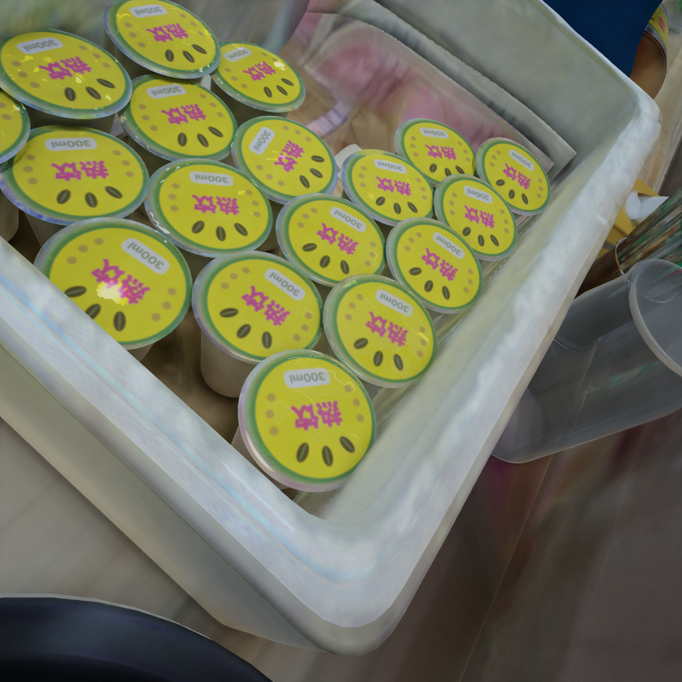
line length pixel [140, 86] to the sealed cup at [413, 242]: 25.0 cm.
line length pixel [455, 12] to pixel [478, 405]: 49.1 cm.
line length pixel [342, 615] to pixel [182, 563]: 11.7 cm.
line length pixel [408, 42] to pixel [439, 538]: 56.8 cm.
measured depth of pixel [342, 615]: 19.5 cm.
